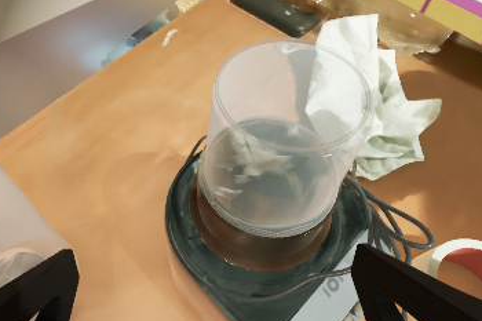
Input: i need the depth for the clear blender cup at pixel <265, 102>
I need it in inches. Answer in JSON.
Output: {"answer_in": 5.4}
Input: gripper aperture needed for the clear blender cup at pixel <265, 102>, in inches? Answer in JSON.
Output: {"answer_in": 2.6}
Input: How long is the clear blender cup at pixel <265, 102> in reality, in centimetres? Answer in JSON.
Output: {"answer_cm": 10.2}
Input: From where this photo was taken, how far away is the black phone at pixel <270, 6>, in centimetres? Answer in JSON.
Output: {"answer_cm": 54.6}
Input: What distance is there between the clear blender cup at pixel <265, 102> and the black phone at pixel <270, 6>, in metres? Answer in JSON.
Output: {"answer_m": 0.484}
